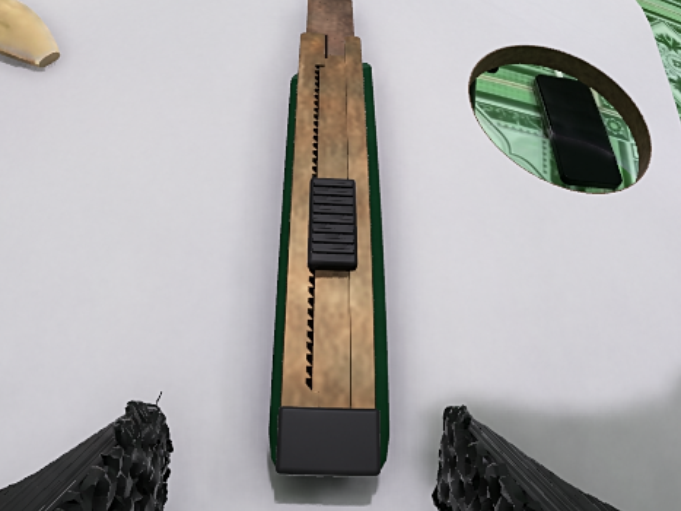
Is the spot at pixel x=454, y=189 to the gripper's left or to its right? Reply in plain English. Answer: Right for the spot at pixel x=454, y=189.
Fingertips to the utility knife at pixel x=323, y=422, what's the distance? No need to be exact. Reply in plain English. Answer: Something like 1 inch.
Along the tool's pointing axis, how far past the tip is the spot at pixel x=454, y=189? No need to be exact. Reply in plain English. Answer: That'd be 4 inches.
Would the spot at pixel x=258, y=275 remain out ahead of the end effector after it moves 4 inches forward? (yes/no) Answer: No.
